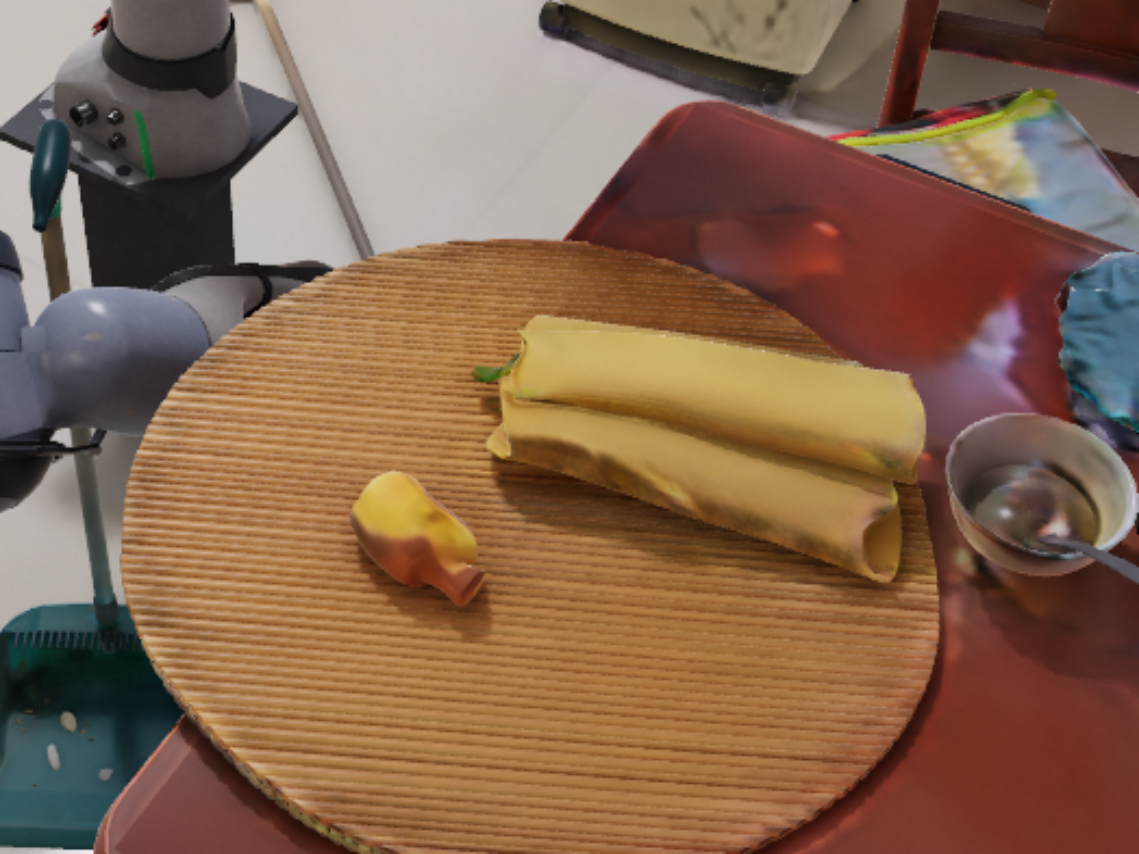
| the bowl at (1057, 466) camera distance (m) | 1.23 |
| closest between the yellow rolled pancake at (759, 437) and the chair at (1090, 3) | yellow rolled pancake |
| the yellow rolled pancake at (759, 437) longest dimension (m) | 0.28 |
